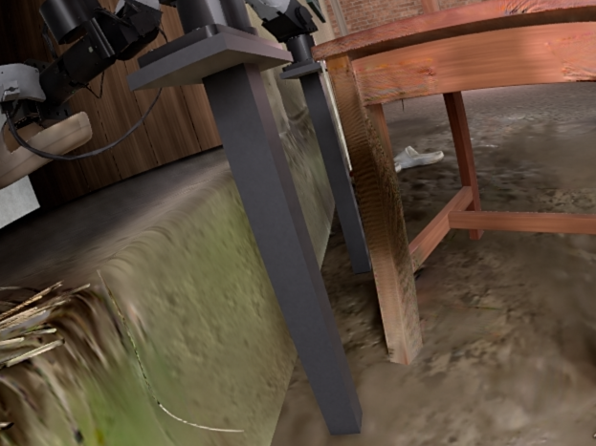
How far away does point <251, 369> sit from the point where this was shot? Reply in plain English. The depth of point <251, 369> is 47.7 centimeters.
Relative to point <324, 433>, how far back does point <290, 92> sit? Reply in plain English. Subtracting the depth of point <324, 433> from that of point <290, 92> gives 77.4 centimeters.
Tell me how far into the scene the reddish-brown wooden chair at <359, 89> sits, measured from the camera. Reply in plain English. The distance from the camera to the reddish-brown wooden chair at <359, 89> is 43.1 centimeters.
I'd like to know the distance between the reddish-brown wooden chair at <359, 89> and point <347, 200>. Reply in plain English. The distance of the reddish-brown wooden chair at <359, 89> from point <347, 200> is about 40.3 centimeters.
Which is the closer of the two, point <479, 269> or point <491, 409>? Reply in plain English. Of point <479, 269> and point <491, 409>, the one in front from the camera's view is point <491, 409>.
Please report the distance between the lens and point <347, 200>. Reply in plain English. The depth of point <347, 200> is 81.6 centimeters.
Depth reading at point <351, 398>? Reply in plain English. Relative to the camera, point <351, 398> sits at a depth of 43.2 centimeters.
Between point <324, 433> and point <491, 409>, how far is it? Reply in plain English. The actual distance between point <491, 409> and point <324, 433> is close to 23.5 centimeters.
